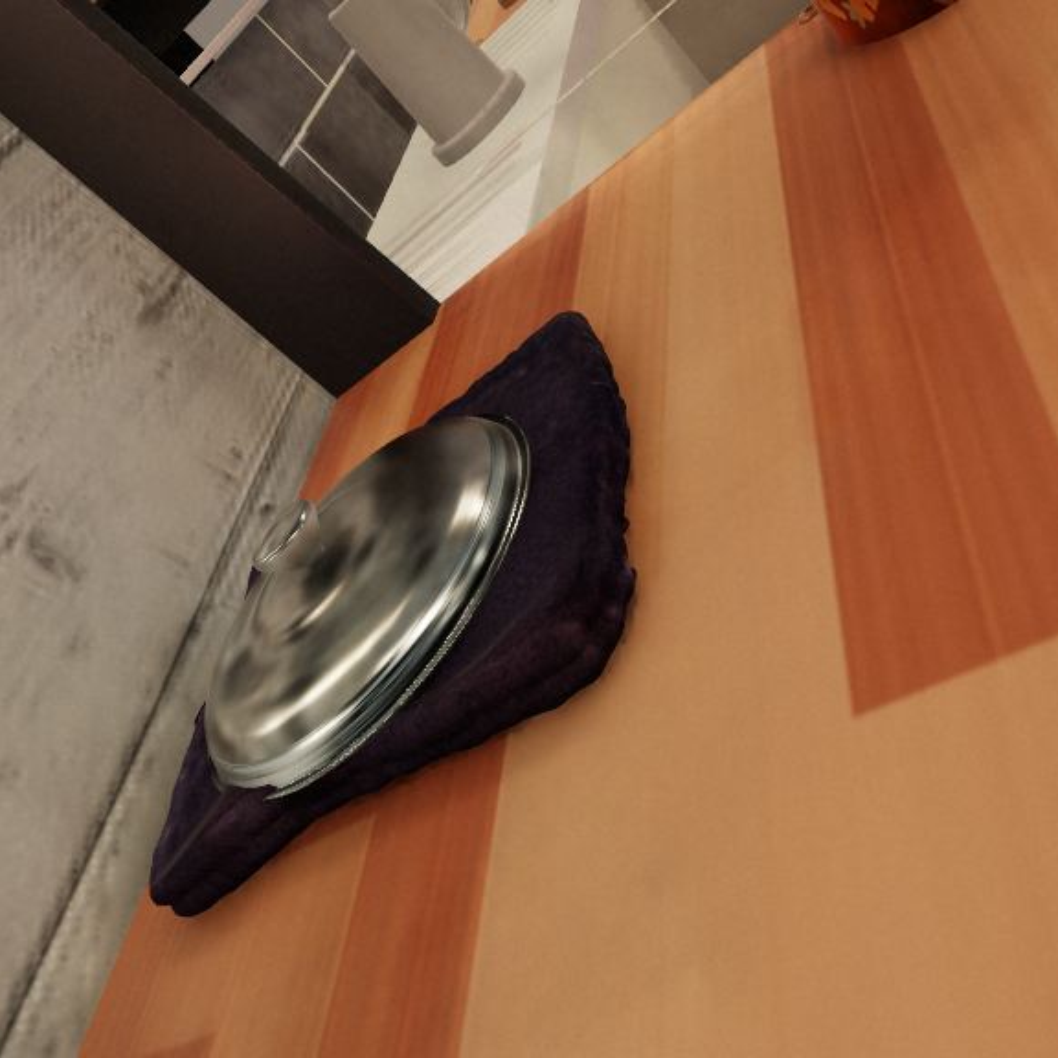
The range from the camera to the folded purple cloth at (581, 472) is 186 millimeters.
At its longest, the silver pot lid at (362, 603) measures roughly 87 millimeters.
